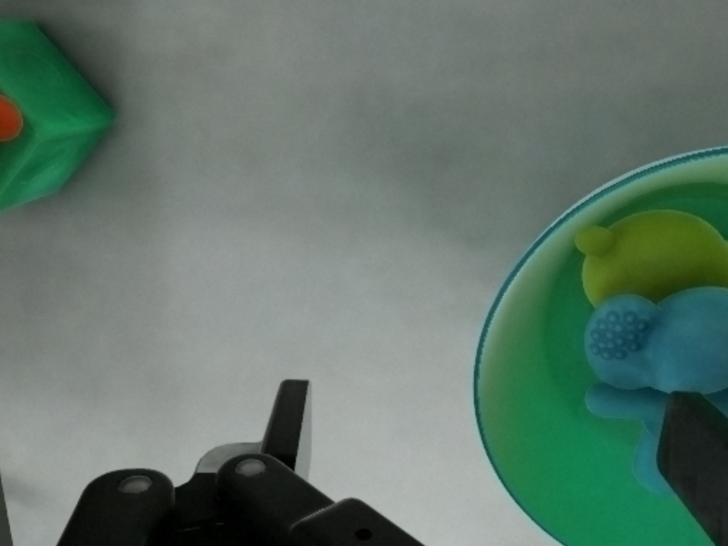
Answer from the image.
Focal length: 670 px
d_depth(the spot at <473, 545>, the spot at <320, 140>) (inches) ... 2.1
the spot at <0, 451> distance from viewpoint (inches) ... 15.9
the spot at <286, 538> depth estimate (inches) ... 3.7
